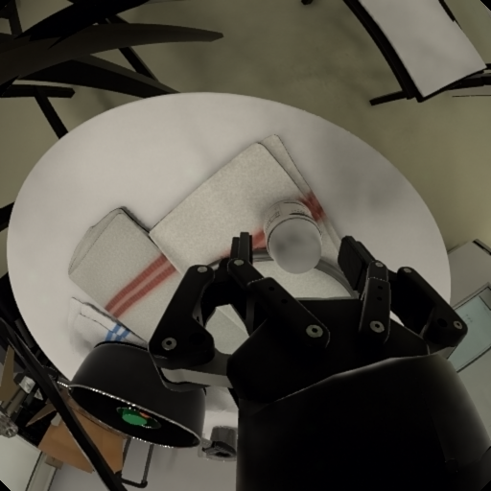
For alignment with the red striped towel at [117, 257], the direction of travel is left.
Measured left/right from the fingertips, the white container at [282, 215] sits 0.4 in left.
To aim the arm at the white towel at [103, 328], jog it 10.3 in left and 7.1 in down.
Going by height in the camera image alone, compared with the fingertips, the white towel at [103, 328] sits lower.
